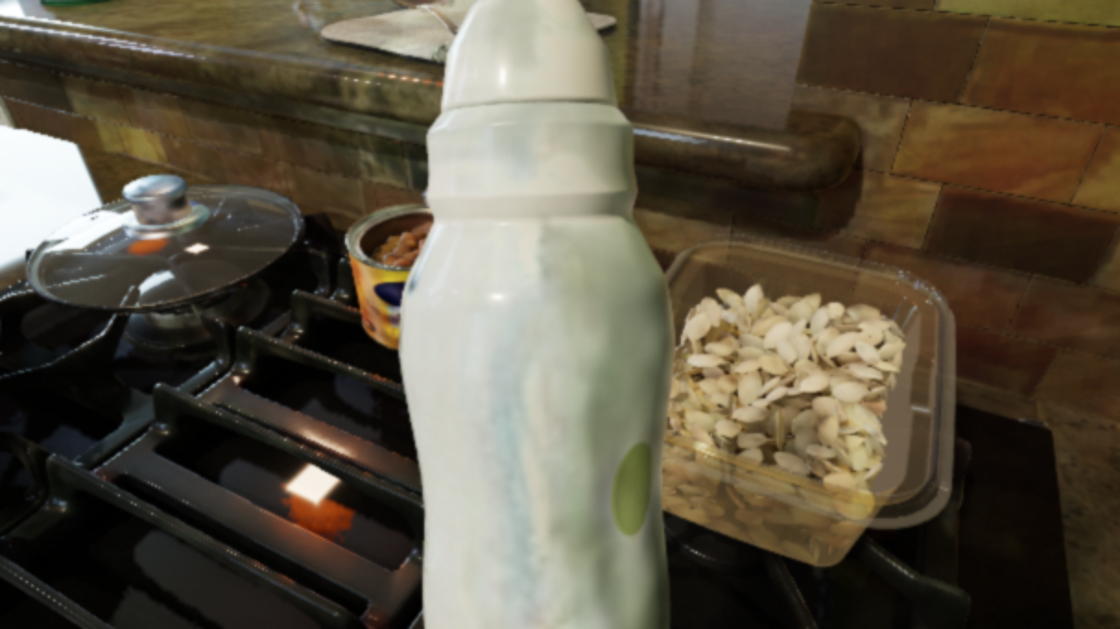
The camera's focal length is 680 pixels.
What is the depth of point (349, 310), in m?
0.460
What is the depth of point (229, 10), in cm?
71.9
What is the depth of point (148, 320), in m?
0.525
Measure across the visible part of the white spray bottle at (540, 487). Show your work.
Physical span ≈ 4.5 cm
Edges: (422, 487), (662, 487)
Span in the image = 662 − 422 = 240 px
